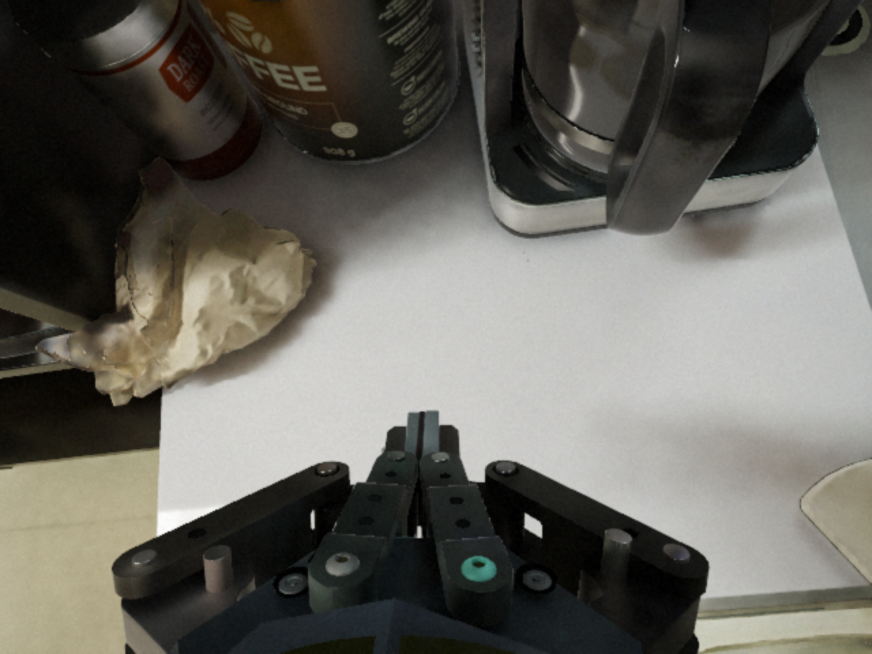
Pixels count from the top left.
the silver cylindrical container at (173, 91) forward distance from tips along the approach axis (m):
0.178
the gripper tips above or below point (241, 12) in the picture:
below
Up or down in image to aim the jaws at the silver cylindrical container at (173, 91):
up
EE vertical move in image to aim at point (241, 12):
up
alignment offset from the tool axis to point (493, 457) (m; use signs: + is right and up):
0.042, -0.077
